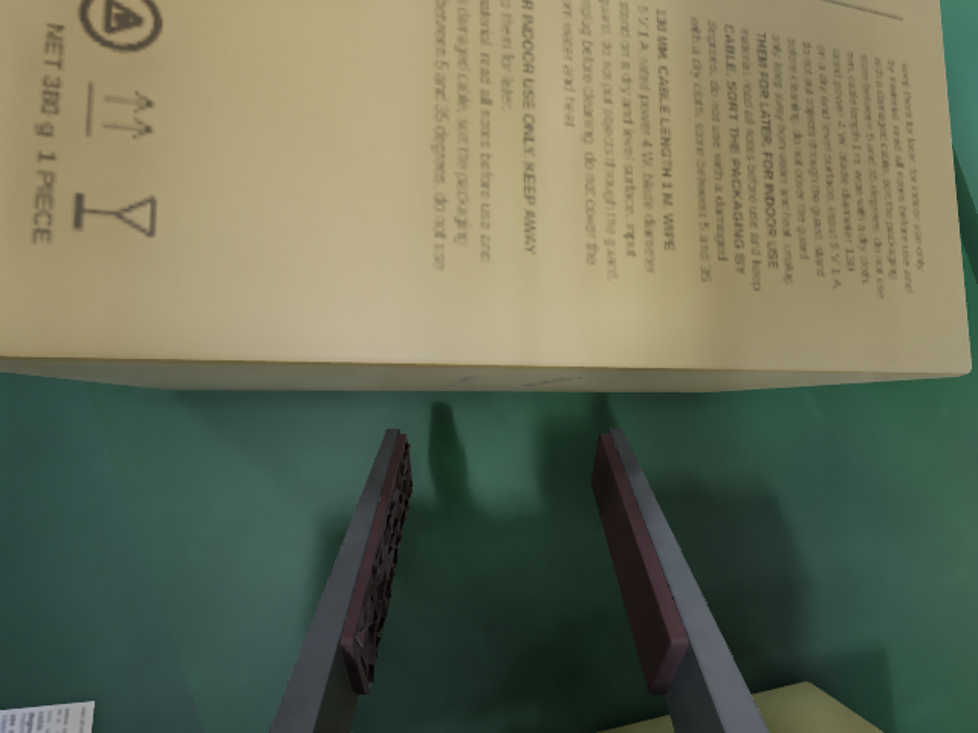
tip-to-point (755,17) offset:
6 centimeters to the right, 10 centimeters up, 3 centimeters forward
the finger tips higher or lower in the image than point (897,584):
higher
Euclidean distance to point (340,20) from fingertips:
10 centimeters
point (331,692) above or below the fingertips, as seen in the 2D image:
below
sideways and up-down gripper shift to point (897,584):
19 centimeters to the right, 11 centimeters down
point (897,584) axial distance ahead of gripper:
3 centimeters
